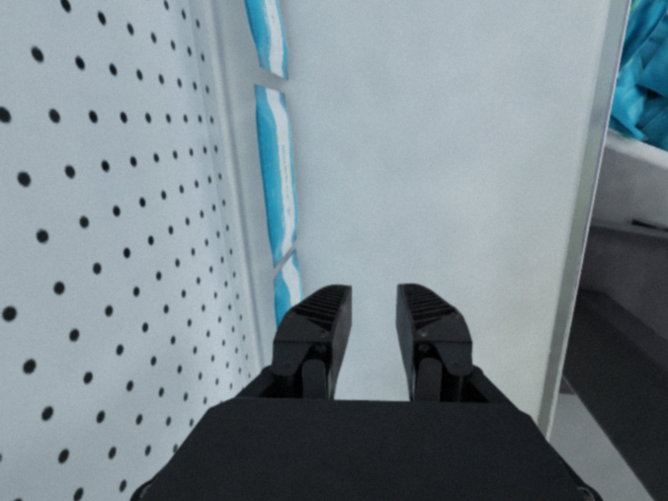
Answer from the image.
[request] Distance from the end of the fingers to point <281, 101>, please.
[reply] 21 cm.
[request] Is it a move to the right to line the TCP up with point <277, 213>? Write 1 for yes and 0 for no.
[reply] 0
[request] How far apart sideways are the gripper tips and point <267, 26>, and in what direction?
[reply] 7 cm to the left.
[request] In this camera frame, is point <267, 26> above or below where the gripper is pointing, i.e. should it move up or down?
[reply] Up.
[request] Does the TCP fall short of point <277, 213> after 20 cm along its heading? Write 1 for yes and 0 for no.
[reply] 0
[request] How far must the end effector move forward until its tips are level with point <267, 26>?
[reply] 12 cm.
